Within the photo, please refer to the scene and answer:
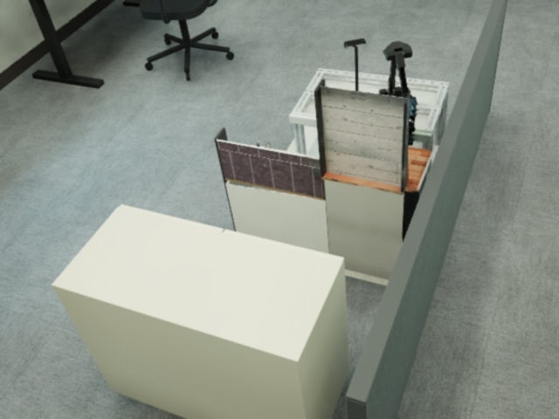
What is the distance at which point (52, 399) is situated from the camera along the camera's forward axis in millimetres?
2497

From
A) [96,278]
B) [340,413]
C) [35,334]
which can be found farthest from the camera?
[35,334]

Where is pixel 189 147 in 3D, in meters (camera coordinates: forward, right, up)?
(3.657, -0.540, 0.377)

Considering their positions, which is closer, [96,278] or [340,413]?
[96,278]

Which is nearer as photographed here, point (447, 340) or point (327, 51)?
point (447, 340)

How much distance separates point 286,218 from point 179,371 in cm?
92.4

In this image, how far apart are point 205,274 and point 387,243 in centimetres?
94.8

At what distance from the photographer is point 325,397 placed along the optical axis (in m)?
2.102

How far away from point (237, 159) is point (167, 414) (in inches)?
42.53

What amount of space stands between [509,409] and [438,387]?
0.863 ft

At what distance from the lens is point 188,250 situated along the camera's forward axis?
80.72 inches

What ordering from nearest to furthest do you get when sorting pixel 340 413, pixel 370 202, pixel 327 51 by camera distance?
1. pixel 340 413
2. pixel 370 202
3. pixel 327 51

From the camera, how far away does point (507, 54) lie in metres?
4.028

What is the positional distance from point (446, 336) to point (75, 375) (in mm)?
1568

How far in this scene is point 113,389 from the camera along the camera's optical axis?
244.9 cm

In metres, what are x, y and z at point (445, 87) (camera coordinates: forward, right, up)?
(2.873, 0.788, 0.577)

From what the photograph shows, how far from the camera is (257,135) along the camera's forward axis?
12.033 feet

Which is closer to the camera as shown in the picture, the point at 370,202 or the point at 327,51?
the point at 370,202

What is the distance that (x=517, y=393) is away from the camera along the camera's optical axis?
230.2cm

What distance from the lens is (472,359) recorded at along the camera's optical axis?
2426 mm

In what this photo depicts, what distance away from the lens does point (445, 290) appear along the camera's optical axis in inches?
105.76

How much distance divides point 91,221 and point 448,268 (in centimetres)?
186.5

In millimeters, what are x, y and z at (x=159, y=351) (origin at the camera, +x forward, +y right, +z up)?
(2016, -399, -472)
